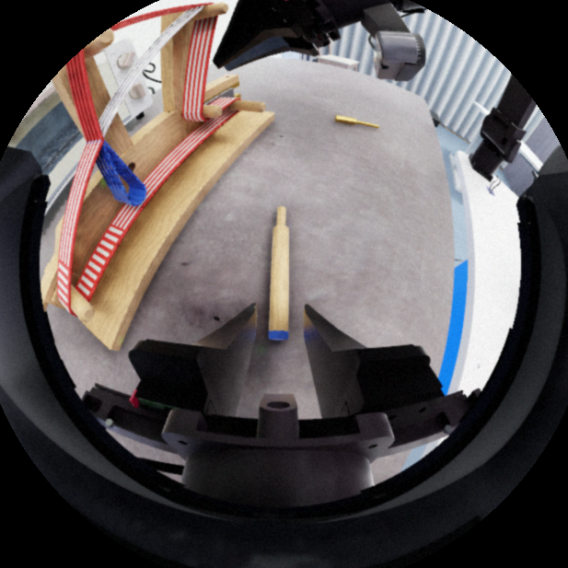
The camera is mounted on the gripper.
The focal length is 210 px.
The camera is separated from the warp at (195, 69) by 11 cm.
Along the camera's viewing axis, pixel (164, 448) is 5 cm out.
Taking depth into account, the heddle peg at (278, 289) and the warp at (195, 69) are 22 cm apart.
